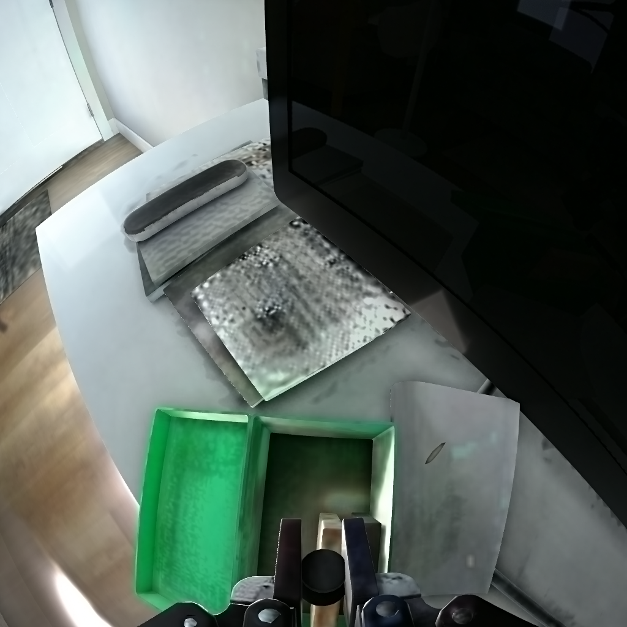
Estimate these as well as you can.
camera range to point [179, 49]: 58 cm
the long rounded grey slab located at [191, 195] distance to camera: 28 cm
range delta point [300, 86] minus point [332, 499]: -3 cm
